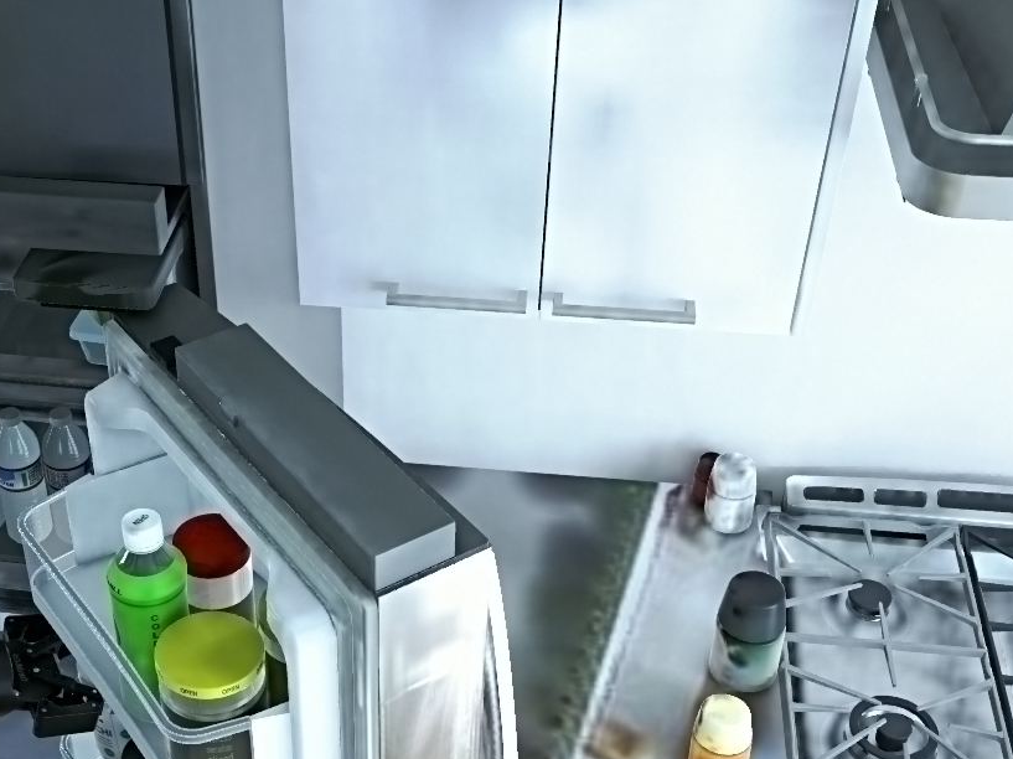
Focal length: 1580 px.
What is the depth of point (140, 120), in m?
1.41
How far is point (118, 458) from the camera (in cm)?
146.3
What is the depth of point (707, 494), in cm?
238.6
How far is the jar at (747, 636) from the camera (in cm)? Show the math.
Actual size: about 16.7 cm
Endpoints: (739, 690), (759, 571)
Apparent size = sqrt((759 - 739)^2 + (690 - 571)^2) = 121 px
Distance from the camera = focal length * actual size / apparent size = 1580 * 16.7 / 121 = 218.1 cm
